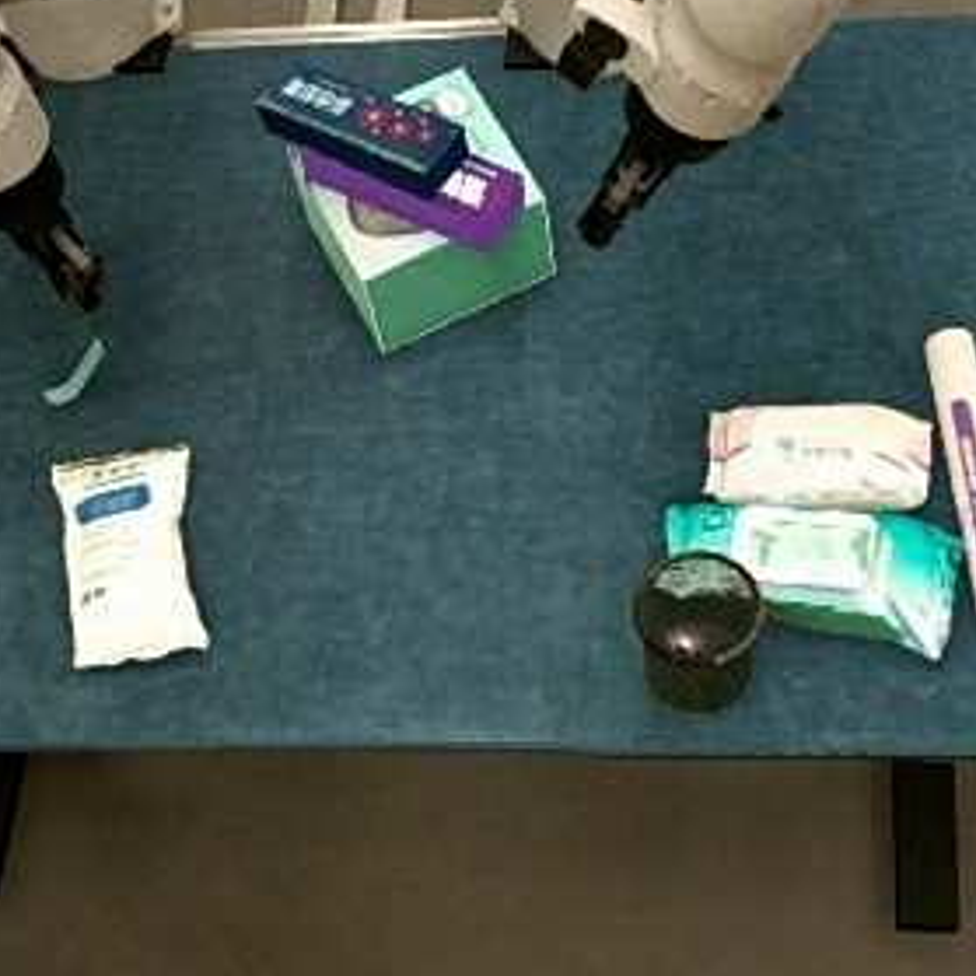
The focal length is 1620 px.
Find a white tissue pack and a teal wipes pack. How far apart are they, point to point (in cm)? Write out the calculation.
White tissue pack: pixel (120, 498), depth ≈ 131.6 cm
Teal wipes pack: pixel (890, 564), depth ≈ 119.0 cm
Offset across the image ≈ 60.0 cm
Depth offset = 131.6 − 119.0 = 12.6 cm
Straight-line distance = √(offset across the image² + depth offset²) = √(60.0² + 12.6²) = 61.3 cm
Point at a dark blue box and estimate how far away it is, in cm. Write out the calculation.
Location: (383, 152)
Opposite edges: (272, 87), (457, 169)
Span in the image = √((457 − 272)² + (169 − 87)²) = 202 px
Physical span ≈ 16.8 cm
Distance = focal length × physical span / span in the image = 1620 × 16.8 / 202 = 134.7 cm
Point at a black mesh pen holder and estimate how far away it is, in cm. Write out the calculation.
Location: (701, 592)
Opposite edges: (699, 550), (699, 717)
Span in the image = 717 − 550 = 167 px
Physical span ≈ 12.5 cm
Distance = focal length × physical span / span in the image = 1620 × 12.5 / 167 = 121.3 cm
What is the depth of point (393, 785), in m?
2.01
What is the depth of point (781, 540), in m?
1.20
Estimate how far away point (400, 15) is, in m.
1.58
